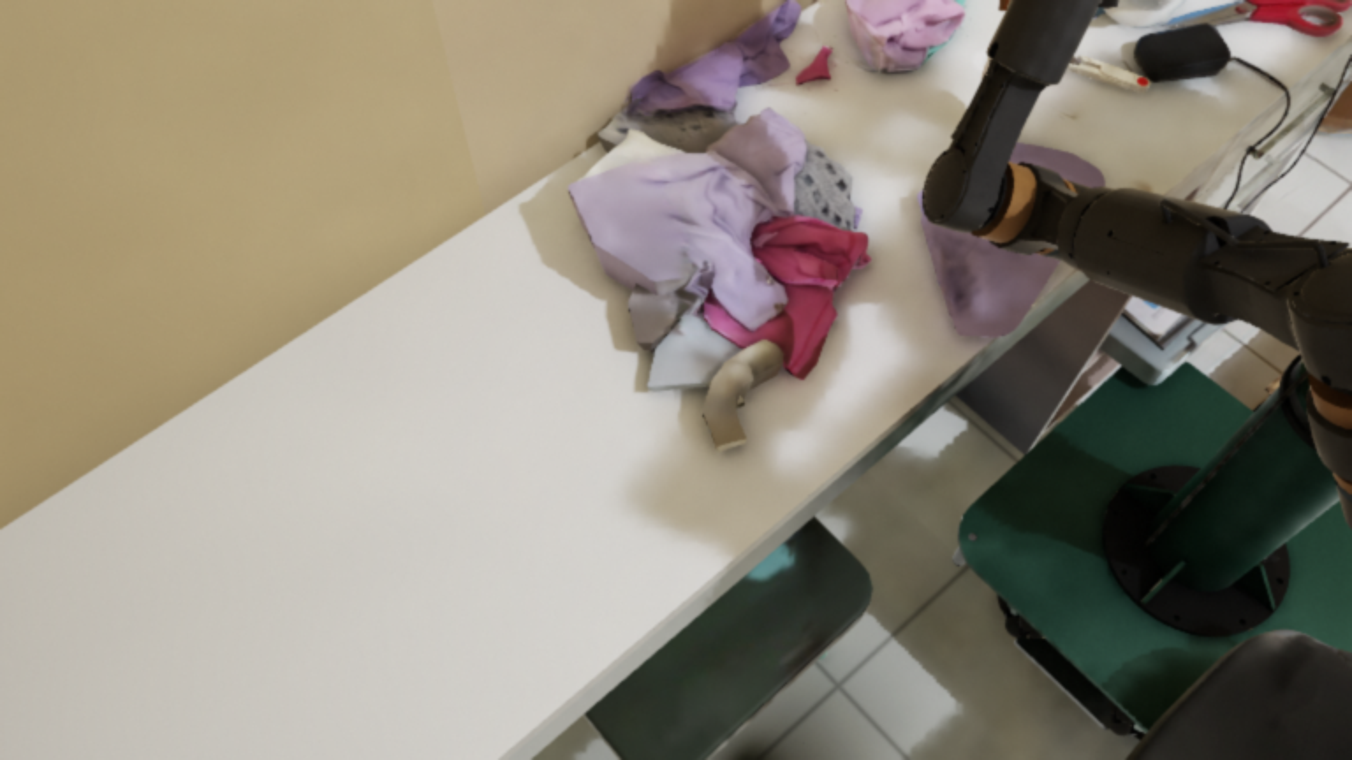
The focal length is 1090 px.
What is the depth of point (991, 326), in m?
1.033
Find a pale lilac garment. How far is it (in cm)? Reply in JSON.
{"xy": [639, 224], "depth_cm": 103.9}
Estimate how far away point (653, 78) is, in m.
1.161
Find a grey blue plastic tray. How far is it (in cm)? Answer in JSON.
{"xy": [1141, 356], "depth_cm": 160.4}
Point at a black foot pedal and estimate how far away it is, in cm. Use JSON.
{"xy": [1203, 50], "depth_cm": 120.5}
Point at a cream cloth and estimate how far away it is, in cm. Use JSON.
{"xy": [631, 145], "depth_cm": 108.4}
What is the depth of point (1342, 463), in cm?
62.2
